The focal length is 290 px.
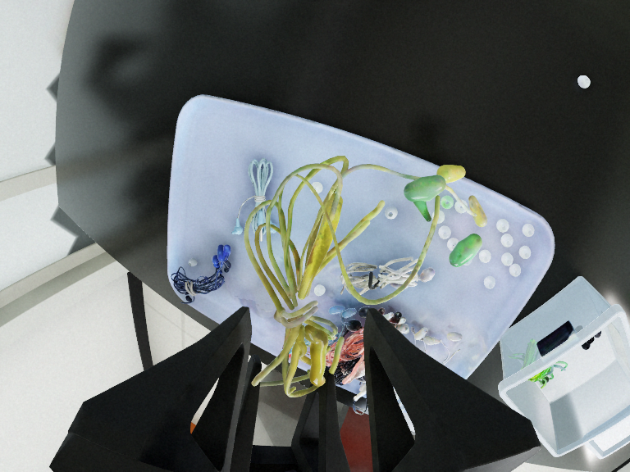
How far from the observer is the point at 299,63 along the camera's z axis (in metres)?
0.22

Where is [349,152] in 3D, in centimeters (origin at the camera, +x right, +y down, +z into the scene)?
(2.8, -6.8, 23.3)

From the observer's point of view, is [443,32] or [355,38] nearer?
[443,32]

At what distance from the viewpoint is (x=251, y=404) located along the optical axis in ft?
0.37

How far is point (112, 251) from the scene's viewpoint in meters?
0.43

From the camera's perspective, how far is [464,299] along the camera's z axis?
23.9 centimetres

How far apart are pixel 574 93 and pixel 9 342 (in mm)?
1376

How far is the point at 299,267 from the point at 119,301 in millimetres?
1359

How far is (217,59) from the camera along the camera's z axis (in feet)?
0.80

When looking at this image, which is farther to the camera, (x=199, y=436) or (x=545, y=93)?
(x=545, y=93)

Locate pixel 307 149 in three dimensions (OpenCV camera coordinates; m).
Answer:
(-0.007, -0.075, 0.245)

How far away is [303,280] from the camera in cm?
9.2

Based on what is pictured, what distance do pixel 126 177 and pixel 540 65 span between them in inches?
19.09

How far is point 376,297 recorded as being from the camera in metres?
0.27

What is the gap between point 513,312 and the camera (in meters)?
0.21

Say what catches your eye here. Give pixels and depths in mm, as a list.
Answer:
- white earphones [368,277]: 239 mm
- navy earphones [221,252]: 299 mm
- light blue earphones [260,174]: 260 mm
- yellow earphones [295,332]: 100 mm

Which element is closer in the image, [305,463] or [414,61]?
[305,463]

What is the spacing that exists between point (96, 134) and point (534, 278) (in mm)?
583
